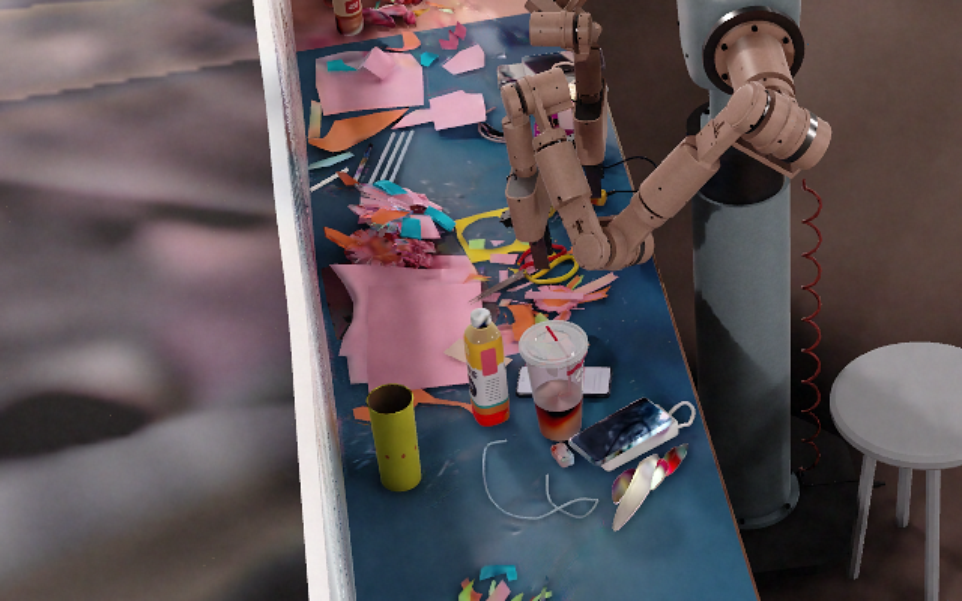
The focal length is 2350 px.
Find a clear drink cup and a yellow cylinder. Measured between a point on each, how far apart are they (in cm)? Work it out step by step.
Clear drink cup: at (550, 394), depth ≈ 373.4 cm
Yellow cylinder: at (388, 436), depth ≈ 367.3 cm
Offset in the image plane ≈ 26.4 cm
Depth offset = 373.4 − 367.3 = 6.1 cm
Straight-line distance = √(offset in the image plane² + depth offset²) = √(26.4² + 6.1²) = 27.1 cm
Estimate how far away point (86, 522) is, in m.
3.76
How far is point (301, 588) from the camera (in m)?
3.60
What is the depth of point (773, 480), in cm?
455.1
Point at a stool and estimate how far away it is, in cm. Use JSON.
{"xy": [905, 383], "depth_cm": 429.9}
